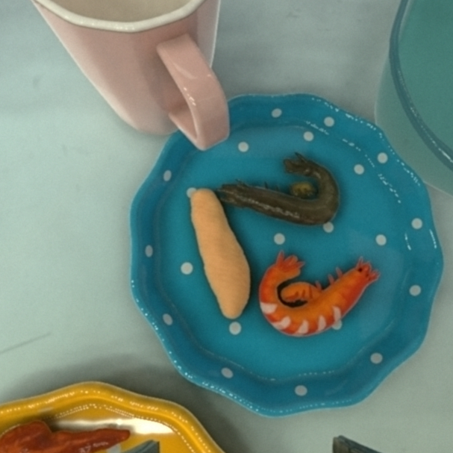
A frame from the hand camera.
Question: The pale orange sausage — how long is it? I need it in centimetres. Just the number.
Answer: 7.8

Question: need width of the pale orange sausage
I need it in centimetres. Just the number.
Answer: 2.3

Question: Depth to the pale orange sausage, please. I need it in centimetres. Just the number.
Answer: 19.0

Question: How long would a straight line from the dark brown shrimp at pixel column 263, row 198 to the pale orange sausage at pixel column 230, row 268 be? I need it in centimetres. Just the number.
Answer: 4.8

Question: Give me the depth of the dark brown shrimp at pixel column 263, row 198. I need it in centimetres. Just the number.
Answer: 20.2

